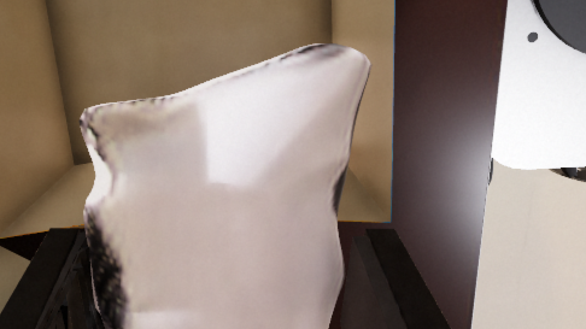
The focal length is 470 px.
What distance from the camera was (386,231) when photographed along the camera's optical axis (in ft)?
0.354

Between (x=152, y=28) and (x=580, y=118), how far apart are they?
61.4cm

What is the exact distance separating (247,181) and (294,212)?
0.046ft

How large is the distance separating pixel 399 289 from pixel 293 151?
0.107 feet

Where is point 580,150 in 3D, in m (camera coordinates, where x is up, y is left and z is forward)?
(0.022, -0.354, 0.657)

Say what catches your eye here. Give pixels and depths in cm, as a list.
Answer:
- white pack (173, 172): 8.9 cm

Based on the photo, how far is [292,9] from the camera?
7.31 inches

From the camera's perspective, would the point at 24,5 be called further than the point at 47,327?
Yes

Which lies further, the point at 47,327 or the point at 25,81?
the point at 25,81

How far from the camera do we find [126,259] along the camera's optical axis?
95 millimetres

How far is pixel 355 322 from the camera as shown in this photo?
10.7 centimetres

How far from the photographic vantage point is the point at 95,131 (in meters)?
0.084

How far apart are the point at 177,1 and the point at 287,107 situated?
0.110 m

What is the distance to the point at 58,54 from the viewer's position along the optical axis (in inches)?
7.06

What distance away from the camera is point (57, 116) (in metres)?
0.180

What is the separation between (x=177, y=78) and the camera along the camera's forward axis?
0.620 ft

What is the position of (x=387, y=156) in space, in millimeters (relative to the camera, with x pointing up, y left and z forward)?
(3, -25, 138)
